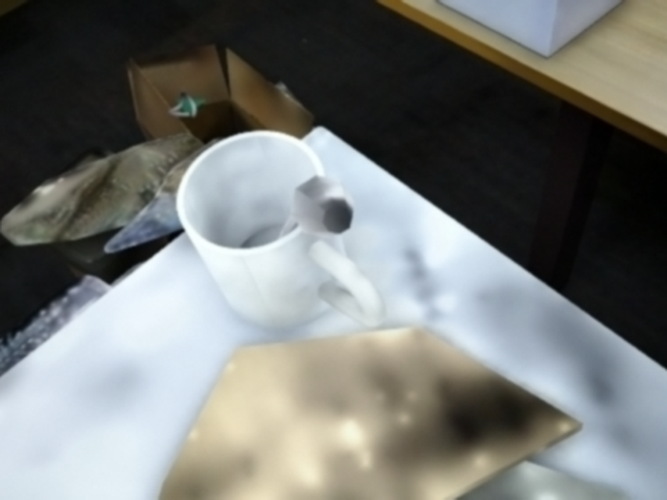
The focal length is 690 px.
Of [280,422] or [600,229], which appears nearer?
[280,422]

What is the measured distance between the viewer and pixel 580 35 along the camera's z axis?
0.658 m

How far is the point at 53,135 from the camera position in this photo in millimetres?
1954

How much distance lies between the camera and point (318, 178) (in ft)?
0.824

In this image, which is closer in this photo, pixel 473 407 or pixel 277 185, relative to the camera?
pixel 473 407

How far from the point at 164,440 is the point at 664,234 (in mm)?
1459

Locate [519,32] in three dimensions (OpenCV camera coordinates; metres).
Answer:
(0.172, -0.202, 0.650)

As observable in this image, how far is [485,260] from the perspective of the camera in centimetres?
36.3

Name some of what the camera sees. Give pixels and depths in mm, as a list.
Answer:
- white mug (268, 274): 307 mm
- white spoon (331, 203): 228 mm

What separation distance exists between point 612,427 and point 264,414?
155 mm

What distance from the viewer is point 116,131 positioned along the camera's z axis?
1.936 m

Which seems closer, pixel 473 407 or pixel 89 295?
pixel 473 407

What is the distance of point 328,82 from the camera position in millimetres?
1957

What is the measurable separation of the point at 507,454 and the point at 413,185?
56.40 inches

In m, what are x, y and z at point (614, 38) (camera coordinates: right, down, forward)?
(0.260, -0.196, 0.650)

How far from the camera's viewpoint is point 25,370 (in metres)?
0.360

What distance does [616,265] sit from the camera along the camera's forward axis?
4.936ft

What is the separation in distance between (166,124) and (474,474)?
120.5 cm
